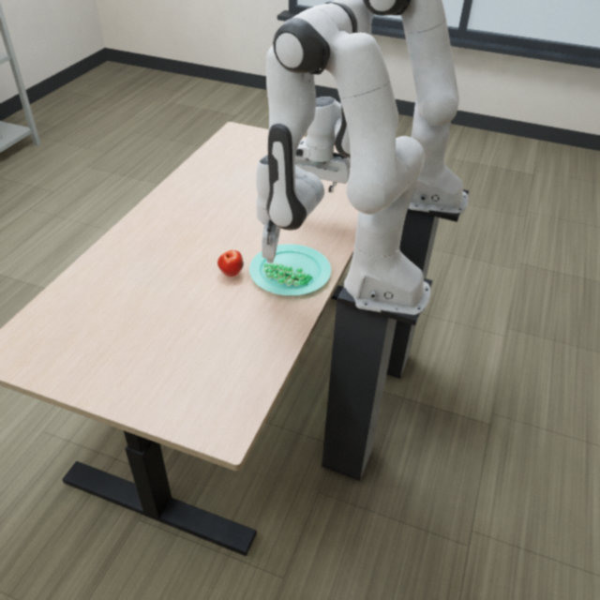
What's the camera's distance to the red apple near (230, 258)? Reply in plain English.

The red apple near (230, 258) sits about 5.6 feet away.

Tell me the distance from the viewpoint to the point at (559, 482). Reply in plain English.

Around 6.7 feet.

how far away is the point at (375, 323) from the camera in this shot
Reply in plain English.

Estimated at 5.1 feet.

Give the depth of the point at (176, 228) relative to the camera. Reply in plain English.

Roughly 6.3 feet from the viewpoint.

